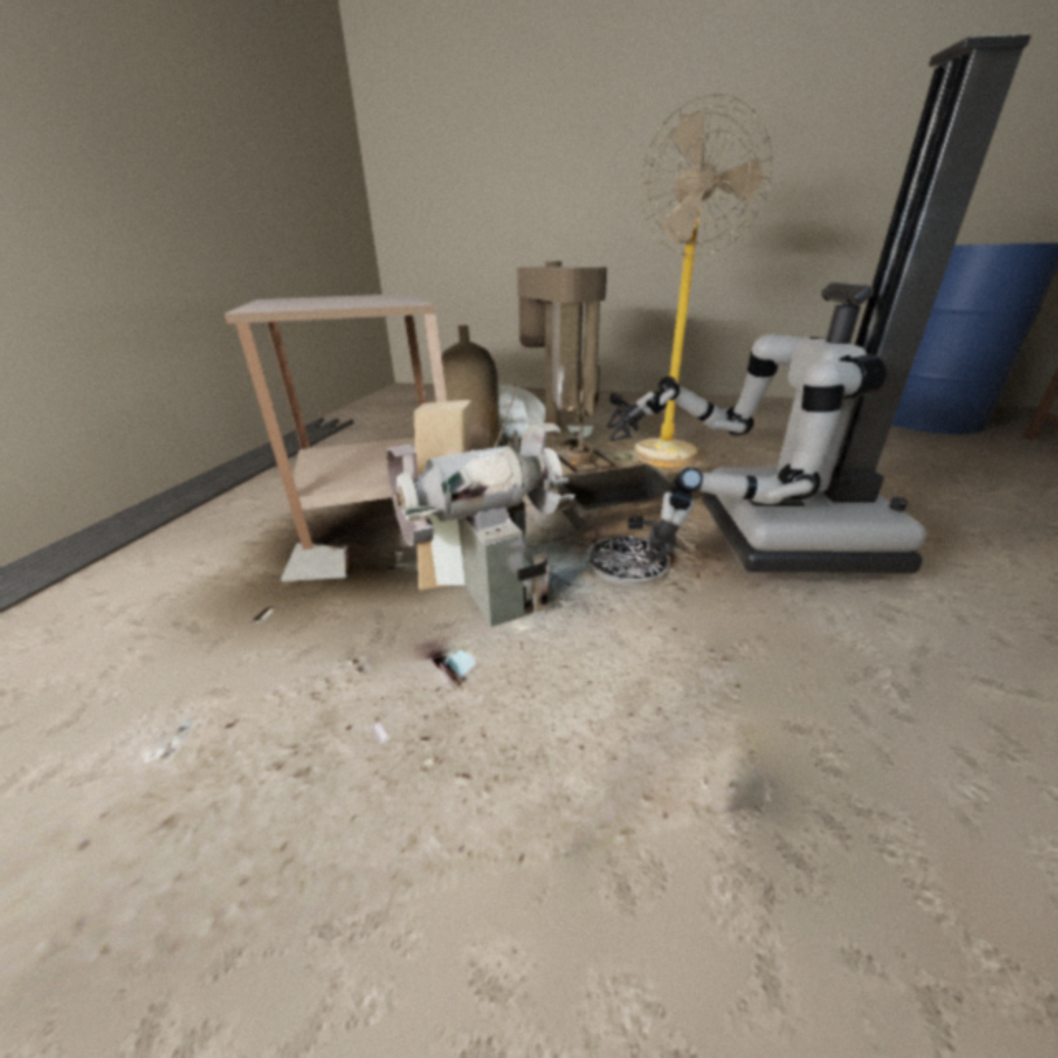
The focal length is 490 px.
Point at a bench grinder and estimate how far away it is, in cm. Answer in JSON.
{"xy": [488, 473], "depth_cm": 117.7}
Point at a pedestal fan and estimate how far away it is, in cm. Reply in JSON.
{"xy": [698, 187], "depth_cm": 173.6}
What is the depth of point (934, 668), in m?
1.144
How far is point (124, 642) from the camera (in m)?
1.278
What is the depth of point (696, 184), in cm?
178.8
